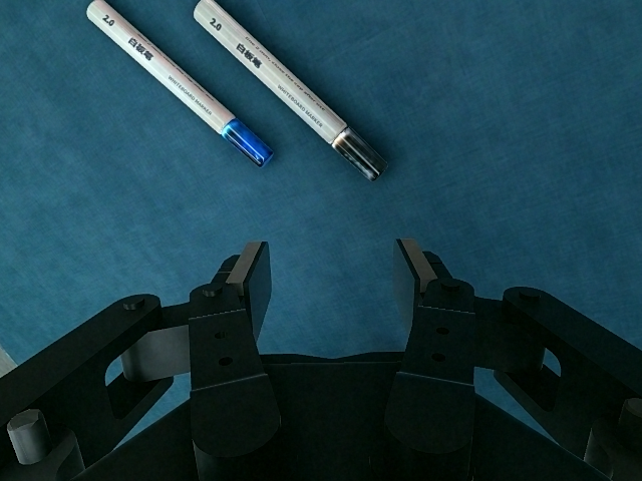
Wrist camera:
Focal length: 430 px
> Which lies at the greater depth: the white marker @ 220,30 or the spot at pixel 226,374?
The white marker @ 220,30
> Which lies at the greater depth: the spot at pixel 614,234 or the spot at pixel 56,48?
The spot at pixel 56,48
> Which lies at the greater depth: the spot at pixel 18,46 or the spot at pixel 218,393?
The spot at pixel 18,46
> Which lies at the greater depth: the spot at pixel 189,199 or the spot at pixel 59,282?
The spot at pixel 59,282
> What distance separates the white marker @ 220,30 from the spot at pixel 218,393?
0.232 meters
